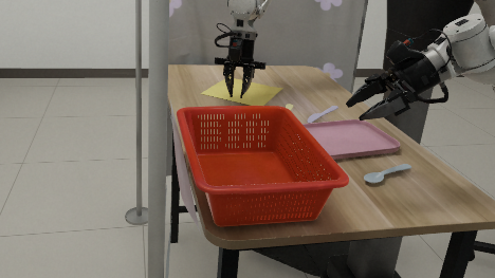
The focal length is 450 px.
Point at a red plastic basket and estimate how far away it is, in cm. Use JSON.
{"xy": [267, 179], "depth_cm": 91.9}
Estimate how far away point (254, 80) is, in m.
1.528
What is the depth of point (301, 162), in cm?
89.4
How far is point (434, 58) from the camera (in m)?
0.861
